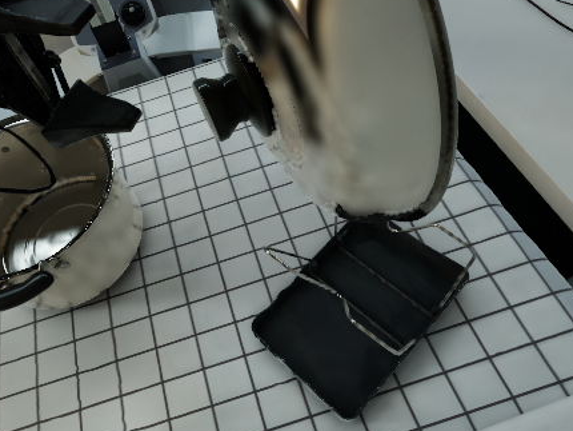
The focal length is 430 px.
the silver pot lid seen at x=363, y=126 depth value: 17.6 cm
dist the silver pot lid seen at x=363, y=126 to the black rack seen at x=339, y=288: 34.1 cm
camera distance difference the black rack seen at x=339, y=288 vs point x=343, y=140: 30.8 cm
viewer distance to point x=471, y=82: 64.6 cm
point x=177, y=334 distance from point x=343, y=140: 36.8 cm
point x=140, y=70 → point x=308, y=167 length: 62.1 cm
